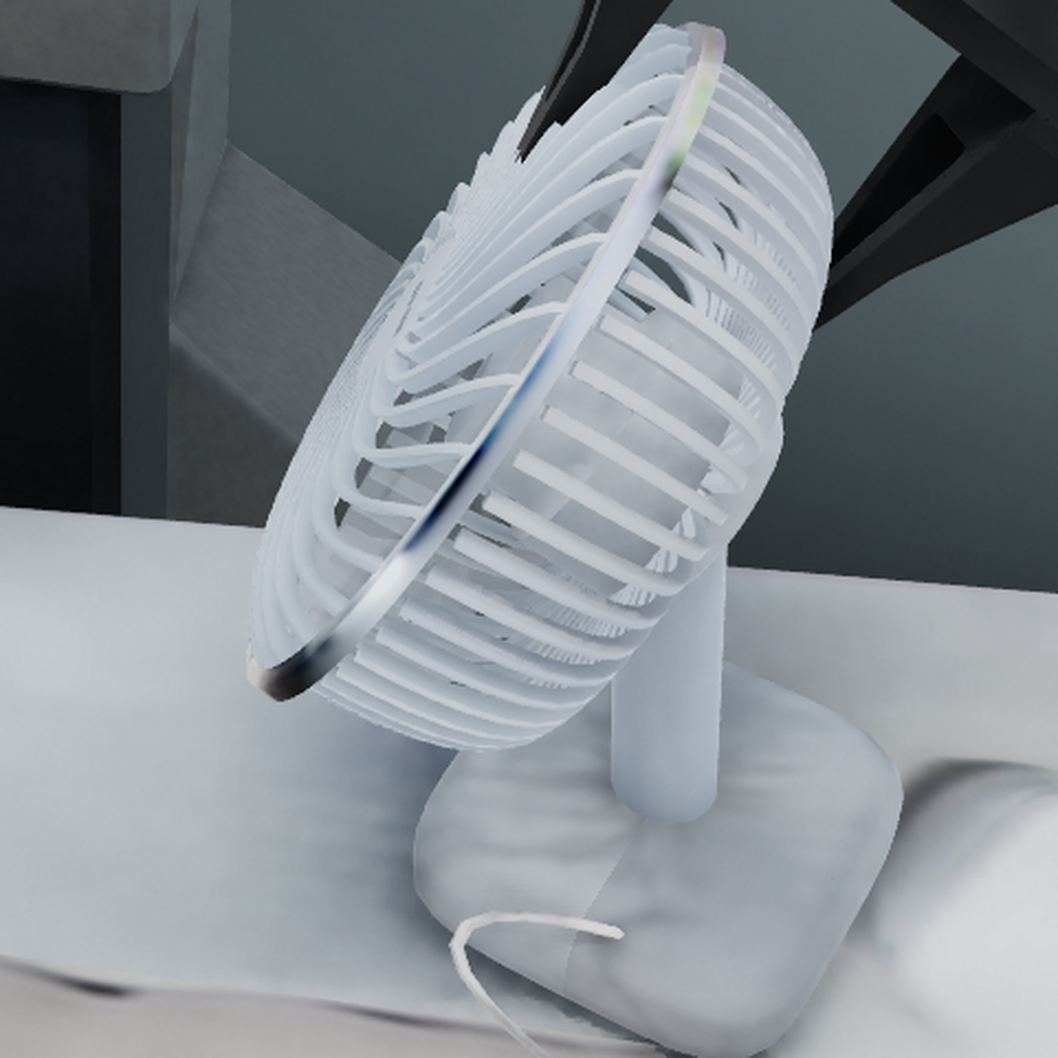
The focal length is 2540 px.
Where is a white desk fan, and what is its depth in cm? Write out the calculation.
Location: (579, 412)
Opposite edges: (501, 130), (609, 1020)
Span in the image = sqrt((609 - 501)^2 + (1020 - 130)^2) = 897 px
Actual span ≈ 20.8 cm
Depth = focal length * actual span / span in the image = 2540 * 20.8 / 897 = 58.9 cm
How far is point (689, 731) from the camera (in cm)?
59.5
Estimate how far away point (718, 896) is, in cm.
59.6
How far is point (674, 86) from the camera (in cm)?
50.9
